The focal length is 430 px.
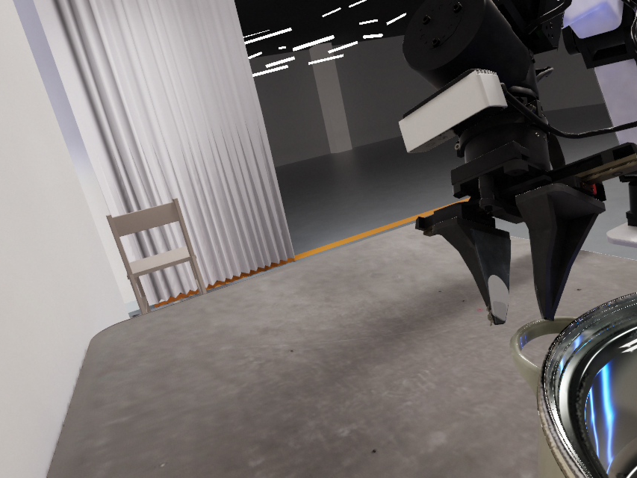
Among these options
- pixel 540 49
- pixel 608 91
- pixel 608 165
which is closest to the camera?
pixel 608 165

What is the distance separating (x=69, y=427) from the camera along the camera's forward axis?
51.5cm

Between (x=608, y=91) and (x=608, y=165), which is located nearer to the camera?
(x=608, y=165)

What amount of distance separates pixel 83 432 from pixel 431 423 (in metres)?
0.39

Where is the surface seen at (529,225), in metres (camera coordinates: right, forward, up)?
(0.134, 0.265, 0.008)

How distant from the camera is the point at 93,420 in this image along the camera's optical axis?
1.698 ft

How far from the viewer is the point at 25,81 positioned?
0.99 meters

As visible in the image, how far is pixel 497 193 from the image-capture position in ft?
0.94

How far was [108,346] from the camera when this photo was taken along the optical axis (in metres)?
0.73

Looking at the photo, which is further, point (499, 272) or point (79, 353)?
point (79, 353)

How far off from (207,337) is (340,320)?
0.21m

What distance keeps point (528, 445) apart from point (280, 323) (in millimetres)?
398

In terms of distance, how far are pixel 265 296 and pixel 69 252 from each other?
0.42m

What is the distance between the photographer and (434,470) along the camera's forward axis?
33.3cm

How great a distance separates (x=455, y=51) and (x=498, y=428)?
302 millimetres

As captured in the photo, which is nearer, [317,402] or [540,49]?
[540,49]

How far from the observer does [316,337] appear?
590mm

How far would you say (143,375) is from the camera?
0.60 meters

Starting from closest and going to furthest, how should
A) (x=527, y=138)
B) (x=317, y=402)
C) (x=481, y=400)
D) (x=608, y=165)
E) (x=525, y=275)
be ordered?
(x=608, y=165), (x=527, y=138), (x=481, y=400), (x=317, y=402), (x=525, y=275)

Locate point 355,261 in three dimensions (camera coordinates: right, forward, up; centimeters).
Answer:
(7.5, 87.0, -4.5)

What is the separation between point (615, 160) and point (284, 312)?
21.19 inches

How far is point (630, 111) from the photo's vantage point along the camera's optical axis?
0.56 m

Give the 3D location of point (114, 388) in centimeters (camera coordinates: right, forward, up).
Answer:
(-27.3, 58.2, -20.1)
